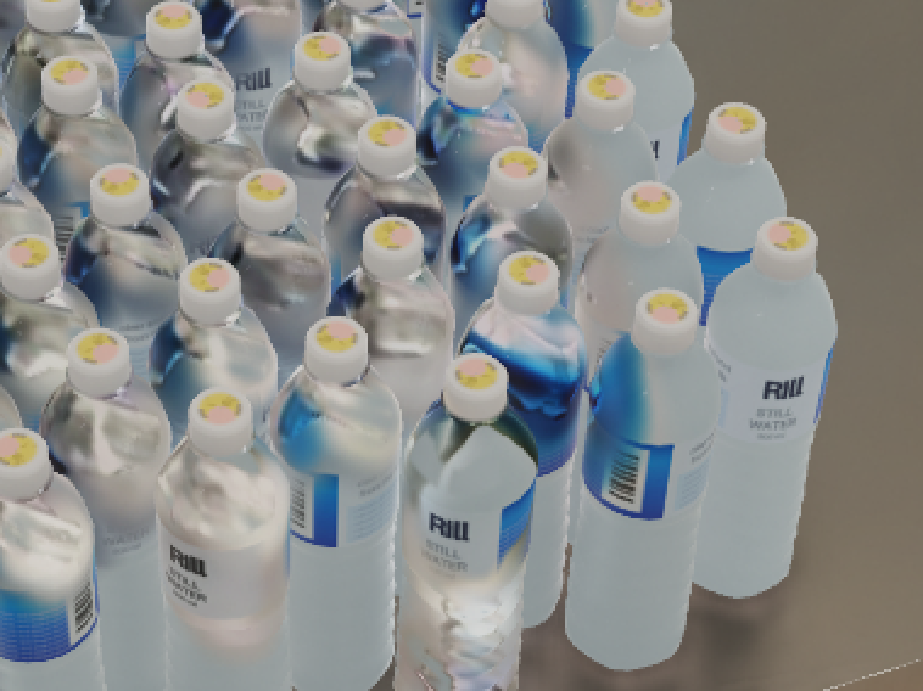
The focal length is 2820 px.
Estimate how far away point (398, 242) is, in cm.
131.3
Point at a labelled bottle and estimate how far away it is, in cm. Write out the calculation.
Location: (653, 441)
Edge pixels: (582, 472), (708, 486)
Apparent size = √((708 − 582)² + (486 − 472)²) = 127 px
True size ≈ 6.0 cm
Depth = focal length × true size ÷ apparent size = 2820 × 6.0 ÷ 127 = 133.2 cm
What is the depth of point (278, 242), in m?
1.349
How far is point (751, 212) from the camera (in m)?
1.384
